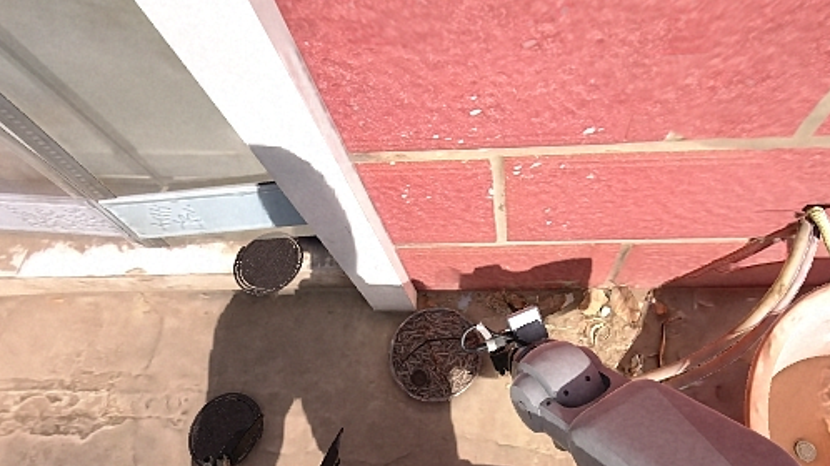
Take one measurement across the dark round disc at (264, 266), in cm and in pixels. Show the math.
Real size ≈ 12.3 cm
Edges: (233, 269), (301, 263)
Size in pixels = √((301 − 233)² + (269 − 263)²) = 68 px
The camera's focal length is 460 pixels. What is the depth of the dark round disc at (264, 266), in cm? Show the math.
Distance = focal length × real size ÷ size in pixels = 460 × 12.3 ÷ 68 = 83.2 cm
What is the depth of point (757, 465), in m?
0.314
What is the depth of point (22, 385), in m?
0.839
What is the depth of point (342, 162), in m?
0.482
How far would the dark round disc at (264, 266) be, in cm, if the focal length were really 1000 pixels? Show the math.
Distance = focal length × real size ÷ size in pixels = 1000 × 12.3 ÷ 68 = 180.9 cm
